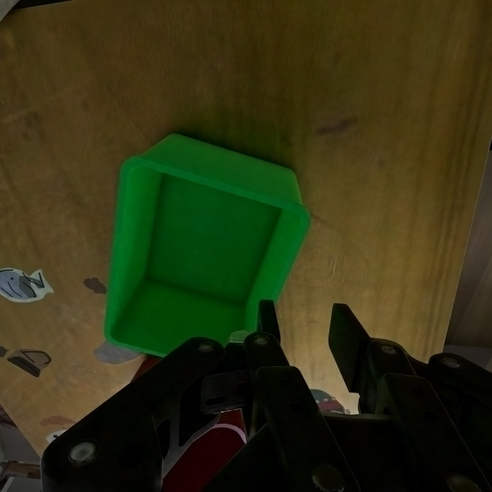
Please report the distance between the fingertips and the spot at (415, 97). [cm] 16.2
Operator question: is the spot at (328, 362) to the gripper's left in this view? no
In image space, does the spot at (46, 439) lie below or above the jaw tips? below
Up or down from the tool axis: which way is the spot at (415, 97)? up
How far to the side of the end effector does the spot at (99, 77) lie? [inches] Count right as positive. -4.8
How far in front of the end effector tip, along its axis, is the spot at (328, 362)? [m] 0.159
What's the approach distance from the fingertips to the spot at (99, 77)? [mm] 97
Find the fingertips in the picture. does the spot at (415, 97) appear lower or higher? higher
